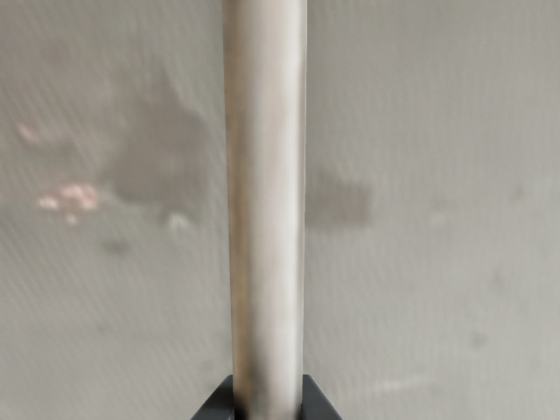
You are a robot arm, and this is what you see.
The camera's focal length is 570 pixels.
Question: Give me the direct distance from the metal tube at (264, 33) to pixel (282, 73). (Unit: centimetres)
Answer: about 0.6 centimetres

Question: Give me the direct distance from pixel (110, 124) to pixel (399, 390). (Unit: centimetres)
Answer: about 10.9 centimetres

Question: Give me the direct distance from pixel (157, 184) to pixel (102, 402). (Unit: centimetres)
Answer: about 6.8 centimetres

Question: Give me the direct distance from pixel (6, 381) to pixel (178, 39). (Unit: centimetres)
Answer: about 10.9 centimetres

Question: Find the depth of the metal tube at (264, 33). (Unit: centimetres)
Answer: about 8.4 centimetres

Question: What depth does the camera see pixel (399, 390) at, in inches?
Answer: about 6.5 inches

